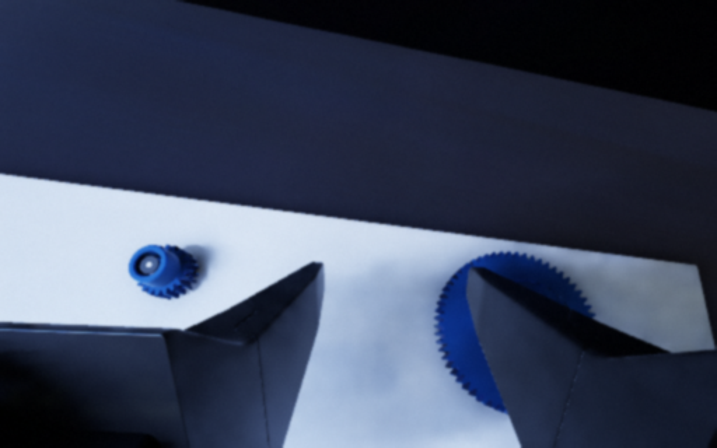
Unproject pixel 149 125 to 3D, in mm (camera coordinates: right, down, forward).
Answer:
(-119, -56, 192)

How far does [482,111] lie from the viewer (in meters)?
0.190

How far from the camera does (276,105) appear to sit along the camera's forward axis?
195 mm

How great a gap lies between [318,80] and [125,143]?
11.4 centimetres

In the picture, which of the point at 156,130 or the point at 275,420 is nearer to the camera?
the point at 275,420

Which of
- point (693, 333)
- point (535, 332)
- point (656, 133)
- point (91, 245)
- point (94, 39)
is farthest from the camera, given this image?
point (94, 39)

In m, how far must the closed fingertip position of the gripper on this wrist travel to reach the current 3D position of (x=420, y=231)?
0.052

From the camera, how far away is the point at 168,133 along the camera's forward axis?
7.46 inches

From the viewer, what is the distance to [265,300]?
76 mm

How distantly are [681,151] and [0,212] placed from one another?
34.8 centimetres

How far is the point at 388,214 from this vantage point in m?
0.168

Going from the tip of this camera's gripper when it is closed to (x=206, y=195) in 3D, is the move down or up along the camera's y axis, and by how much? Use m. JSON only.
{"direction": "up", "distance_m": 0.033}

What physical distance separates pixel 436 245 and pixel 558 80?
131 mm

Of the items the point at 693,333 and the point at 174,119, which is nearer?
the point at 693,333

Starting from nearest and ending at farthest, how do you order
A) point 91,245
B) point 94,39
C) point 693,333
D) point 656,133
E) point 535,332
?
1. point 535,332
2. point 693,333
3. point 91,245
4. point 656,133
5. point 94,39

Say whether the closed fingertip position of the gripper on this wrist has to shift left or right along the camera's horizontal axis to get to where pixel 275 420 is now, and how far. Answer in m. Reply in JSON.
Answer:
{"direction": "left", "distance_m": 0.030}

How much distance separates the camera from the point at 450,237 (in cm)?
15.7

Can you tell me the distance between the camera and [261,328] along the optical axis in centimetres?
6.3

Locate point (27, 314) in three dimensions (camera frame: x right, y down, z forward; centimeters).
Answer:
(-14.5, 4.0, 14.8)

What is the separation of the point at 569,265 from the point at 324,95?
0.506ft

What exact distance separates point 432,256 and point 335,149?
0.078m

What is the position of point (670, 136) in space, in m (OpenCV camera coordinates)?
(0.167, -0.047, 0.181)

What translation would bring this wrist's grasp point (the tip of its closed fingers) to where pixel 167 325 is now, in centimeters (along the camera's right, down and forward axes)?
(-9.4, 2.5, 3.3)

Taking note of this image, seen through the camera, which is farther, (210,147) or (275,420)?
(210,147)

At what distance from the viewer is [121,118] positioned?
19.4 centimetres

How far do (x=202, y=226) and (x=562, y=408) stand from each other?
153 mm

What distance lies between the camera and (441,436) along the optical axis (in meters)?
0.128
